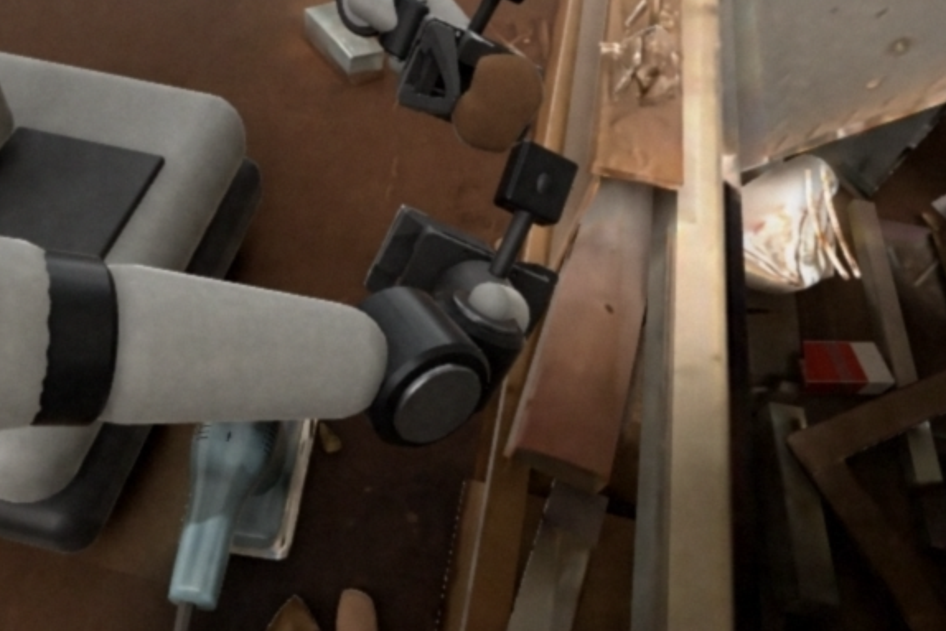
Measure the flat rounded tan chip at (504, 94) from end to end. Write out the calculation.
Real span ~ 7.6 cm
Opposite edges: (476, 148), (524, 57)
Span in the image = sqrt((524 - 476)**2 + (148 - 57)**2) = 103 px
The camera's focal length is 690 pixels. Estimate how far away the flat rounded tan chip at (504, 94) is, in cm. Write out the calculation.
Distance = focal length * real span / span in the image = 690 * 7.6 / 103 = 50.9 cm
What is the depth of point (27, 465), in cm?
49.8
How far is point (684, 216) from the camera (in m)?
0.629
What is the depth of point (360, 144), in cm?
98.6
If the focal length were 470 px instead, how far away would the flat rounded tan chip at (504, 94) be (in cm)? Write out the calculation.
Distance = focal length * real span / span in the image = 470 * 7.6 / 103 = 34.7 cm
